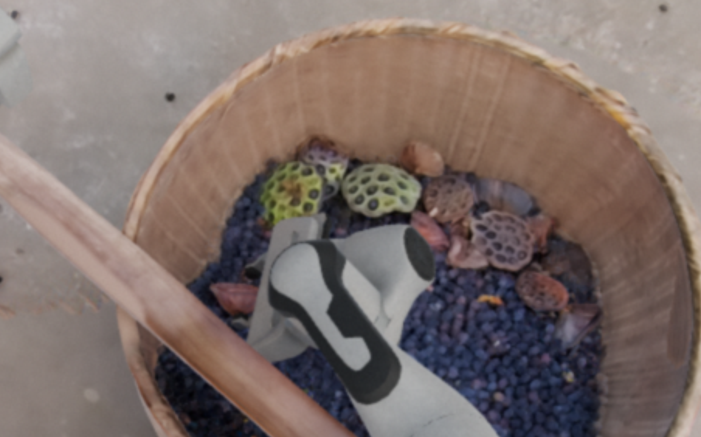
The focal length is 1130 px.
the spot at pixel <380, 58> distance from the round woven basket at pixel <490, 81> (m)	0.15
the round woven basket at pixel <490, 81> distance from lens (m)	1.52
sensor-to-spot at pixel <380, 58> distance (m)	1.53
